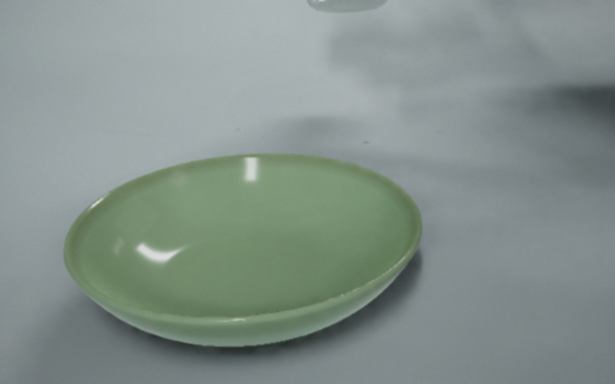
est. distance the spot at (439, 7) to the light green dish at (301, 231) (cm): 34.9
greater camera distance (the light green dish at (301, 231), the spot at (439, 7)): spot at (439, 7)
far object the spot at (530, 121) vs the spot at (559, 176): spot at (530, 121)
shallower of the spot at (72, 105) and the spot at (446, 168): spot at (446, 168)
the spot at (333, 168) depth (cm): 26.9
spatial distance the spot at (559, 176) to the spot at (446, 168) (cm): 4.2
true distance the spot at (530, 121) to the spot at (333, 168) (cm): 12.8
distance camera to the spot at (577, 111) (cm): 36.7
